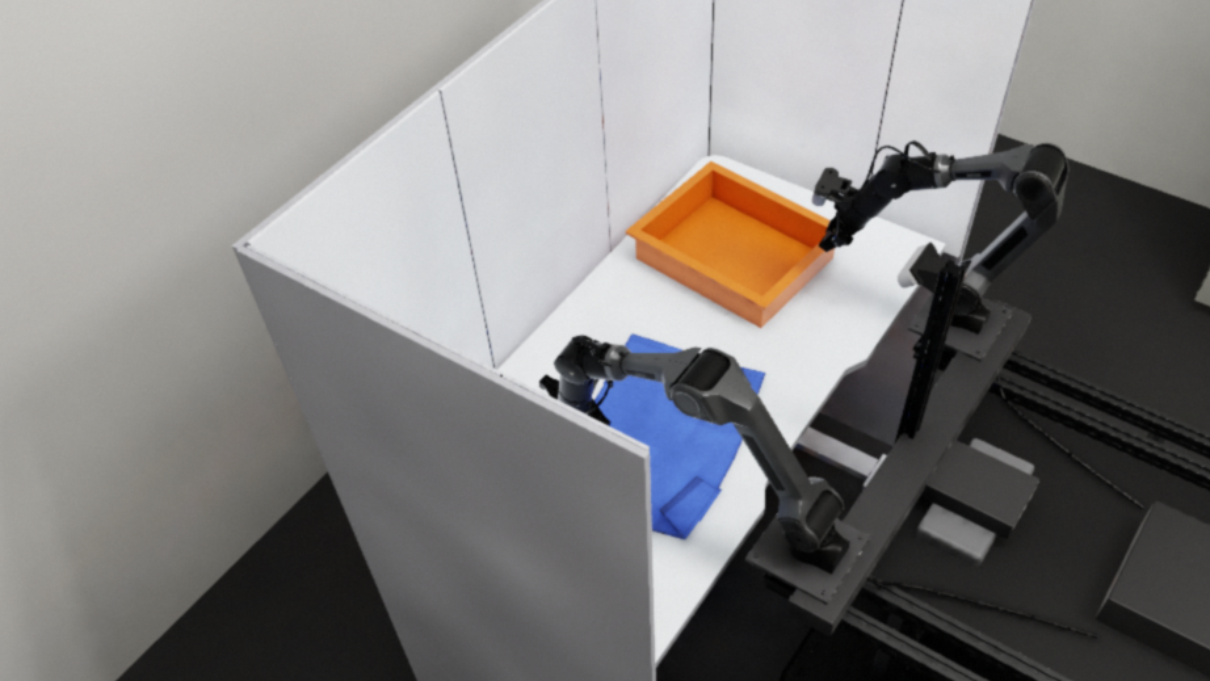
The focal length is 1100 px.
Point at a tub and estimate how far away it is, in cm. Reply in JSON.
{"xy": [752, 248], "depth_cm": 232.5}
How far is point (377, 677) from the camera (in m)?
2.535
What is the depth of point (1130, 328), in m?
3.178
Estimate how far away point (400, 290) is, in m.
1.764
